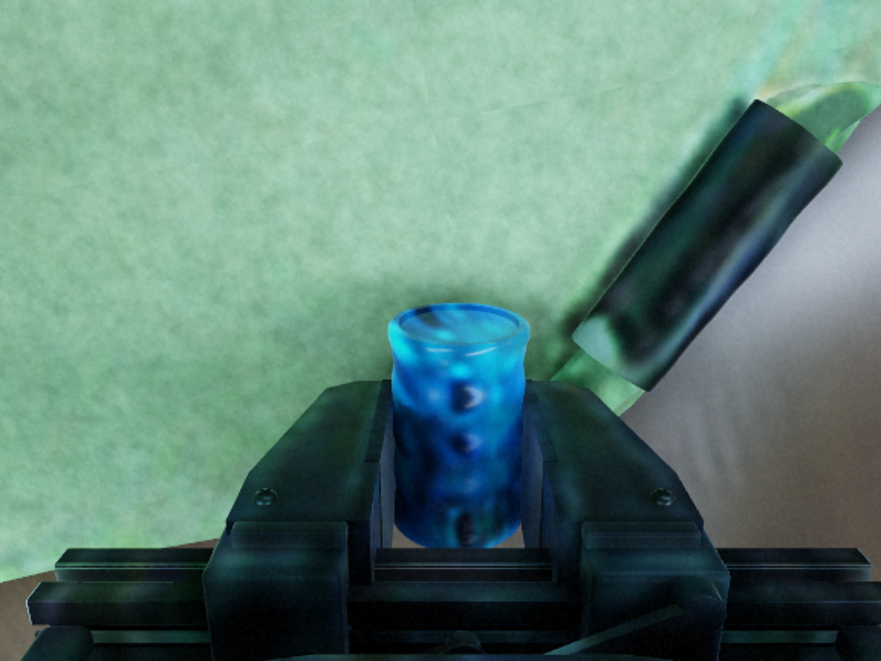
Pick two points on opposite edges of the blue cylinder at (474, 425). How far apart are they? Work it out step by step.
True span ≈ 2.1 cm
Endpoints: (393, 425), (523, 425)
Span in pixels = 523 - 393 = 130 px
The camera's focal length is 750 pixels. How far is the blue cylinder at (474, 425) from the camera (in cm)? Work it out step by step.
Depth = focal length * true span / span in pixels = 750 * 2.1 / 130 = 12.1 cm
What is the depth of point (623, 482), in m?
0.09
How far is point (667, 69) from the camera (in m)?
0.12
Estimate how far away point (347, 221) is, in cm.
12.9
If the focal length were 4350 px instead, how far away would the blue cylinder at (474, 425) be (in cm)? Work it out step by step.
Depth = focal length * true span / span in pixels = 4350 * 2.1 / 130 = 70.3 cm
